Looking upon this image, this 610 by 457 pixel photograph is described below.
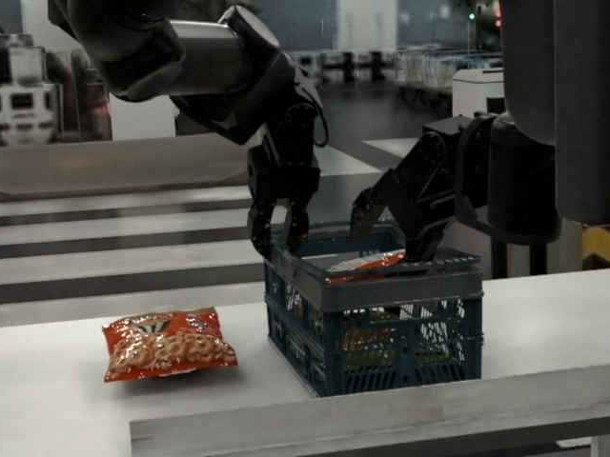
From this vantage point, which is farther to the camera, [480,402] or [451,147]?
[480,402]

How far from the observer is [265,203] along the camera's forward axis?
1.285m

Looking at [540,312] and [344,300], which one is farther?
[540,312]

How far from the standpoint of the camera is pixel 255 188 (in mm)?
1239

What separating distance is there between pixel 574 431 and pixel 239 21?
586 millimetres

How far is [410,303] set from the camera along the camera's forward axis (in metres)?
1.163

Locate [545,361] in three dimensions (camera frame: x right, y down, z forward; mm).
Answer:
(315, 174, 1327)

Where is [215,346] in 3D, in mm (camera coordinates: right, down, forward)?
(-114, 151, 1301)

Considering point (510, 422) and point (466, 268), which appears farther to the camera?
point (466, 268)

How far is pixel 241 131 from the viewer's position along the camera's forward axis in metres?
1.160

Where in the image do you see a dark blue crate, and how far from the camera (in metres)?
(456,283), 1.177 metres

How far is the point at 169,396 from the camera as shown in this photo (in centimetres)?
126.1

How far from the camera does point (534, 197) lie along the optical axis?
38.41 inches

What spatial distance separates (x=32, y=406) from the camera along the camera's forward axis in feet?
4.098

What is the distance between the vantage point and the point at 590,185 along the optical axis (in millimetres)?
624

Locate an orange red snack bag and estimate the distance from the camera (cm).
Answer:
(170,354), 127.8 cm

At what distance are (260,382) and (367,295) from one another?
22.9 cm

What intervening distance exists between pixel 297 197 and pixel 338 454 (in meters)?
0.352

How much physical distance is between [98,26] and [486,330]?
842 millimetres
